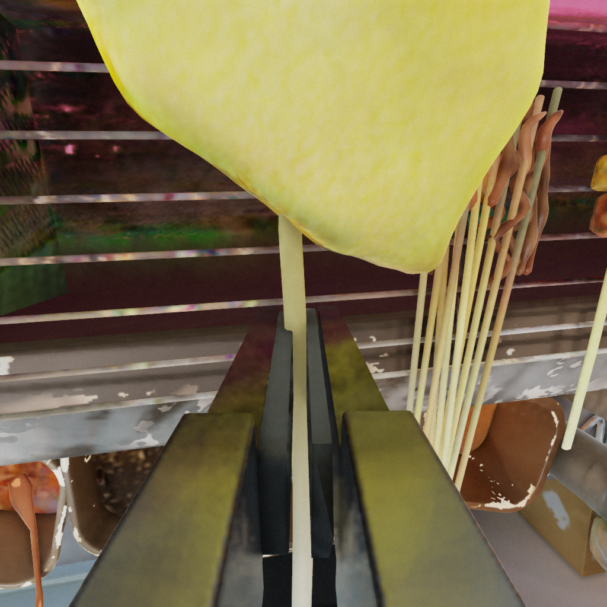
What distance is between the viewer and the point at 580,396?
0.560ft

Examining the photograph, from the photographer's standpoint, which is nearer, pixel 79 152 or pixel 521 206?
pixel 521 206

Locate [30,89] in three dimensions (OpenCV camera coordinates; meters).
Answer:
(-0.203, -0.159, 0.264)

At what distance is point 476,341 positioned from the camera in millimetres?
179

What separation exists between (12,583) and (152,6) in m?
0.43

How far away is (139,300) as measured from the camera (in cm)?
25.1

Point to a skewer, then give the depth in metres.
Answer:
(444, 449), 0.163 metres

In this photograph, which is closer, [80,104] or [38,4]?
[38,4]

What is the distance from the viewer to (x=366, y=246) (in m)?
0.05

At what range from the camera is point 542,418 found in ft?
1.19

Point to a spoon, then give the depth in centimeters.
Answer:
[25, 501], 33.2 centimeters

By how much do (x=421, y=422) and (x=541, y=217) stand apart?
227 mm

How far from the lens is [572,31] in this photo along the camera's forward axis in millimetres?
300

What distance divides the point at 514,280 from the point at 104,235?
32.5 cm

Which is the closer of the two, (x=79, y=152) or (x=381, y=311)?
(x=381, y=311)

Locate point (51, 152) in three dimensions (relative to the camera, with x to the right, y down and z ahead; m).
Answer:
(-0.195, -0.117, 0.274)

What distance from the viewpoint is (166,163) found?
0.29 metres

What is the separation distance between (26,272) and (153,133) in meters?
0.18

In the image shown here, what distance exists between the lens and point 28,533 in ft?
1.10
